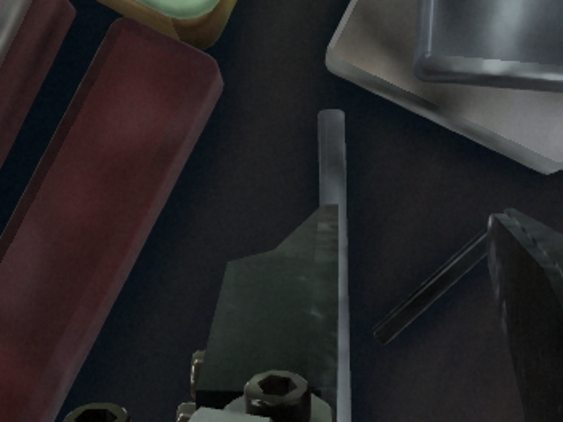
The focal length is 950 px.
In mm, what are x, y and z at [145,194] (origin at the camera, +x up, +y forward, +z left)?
(4, 217, 31)

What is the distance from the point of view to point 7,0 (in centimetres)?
20.2

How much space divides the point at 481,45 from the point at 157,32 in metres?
0.07

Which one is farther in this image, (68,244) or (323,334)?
(68,244)

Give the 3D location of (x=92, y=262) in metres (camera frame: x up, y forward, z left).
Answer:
(-0.012, 0.215, 0.043)

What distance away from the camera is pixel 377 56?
229 millimetres

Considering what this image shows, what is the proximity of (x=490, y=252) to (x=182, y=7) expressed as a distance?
0.331 feet

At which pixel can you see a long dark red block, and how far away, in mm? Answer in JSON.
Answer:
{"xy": [129, 170], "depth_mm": 216}

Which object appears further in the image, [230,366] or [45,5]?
[45,5]

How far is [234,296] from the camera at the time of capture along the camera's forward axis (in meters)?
0.10

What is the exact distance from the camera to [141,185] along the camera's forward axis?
8.51 inches

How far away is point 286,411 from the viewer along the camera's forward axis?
0.232 feet

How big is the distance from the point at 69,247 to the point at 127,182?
0.065 feet

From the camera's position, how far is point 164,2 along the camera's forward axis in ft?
0.68

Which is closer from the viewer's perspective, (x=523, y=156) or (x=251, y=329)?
(x=251, y=329)

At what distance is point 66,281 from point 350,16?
0.09m

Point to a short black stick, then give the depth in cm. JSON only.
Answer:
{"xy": [413, 307], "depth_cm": 23.2}

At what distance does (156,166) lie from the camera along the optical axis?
217 mm

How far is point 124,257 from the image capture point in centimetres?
21.8
